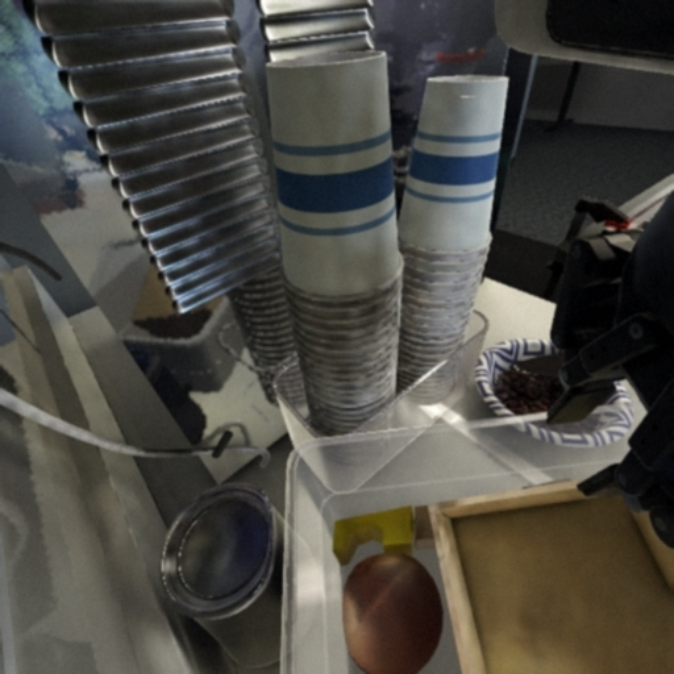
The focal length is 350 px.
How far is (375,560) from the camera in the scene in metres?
0.282

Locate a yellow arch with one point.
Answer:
[392,539]

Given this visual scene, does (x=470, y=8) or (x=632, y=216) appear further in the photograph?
(x=632, y=216)

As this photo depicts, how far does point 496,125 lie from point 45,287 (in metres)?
0.698

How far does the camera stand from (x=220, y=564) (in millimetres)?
215

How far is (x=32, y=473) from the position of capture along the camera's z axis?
20.2 centimetres

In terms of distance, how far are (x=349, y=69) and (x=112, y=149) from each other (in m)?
0.128

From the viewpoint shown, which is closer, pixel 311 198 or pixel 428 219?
pixel 311 198

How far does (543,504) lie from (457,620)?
110mm

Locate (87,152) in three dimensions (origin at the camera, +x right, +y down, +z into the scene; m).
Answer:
(-0.126, -0.094, 0.176)

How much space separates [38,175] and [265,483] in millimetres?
312

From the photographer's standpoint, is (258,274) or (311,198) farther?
(258,274)

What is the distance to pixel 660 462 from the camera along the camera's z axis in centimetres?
12.7

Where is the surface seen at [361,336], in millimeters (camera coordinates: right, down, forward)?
(17, 0, 243)

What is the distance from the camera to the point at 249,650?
0.236 m

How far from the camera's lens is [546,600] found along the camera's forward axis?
9.39 inches

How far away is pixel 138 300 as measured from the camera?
0.226m

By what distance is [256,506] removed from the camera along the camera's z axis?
237mm
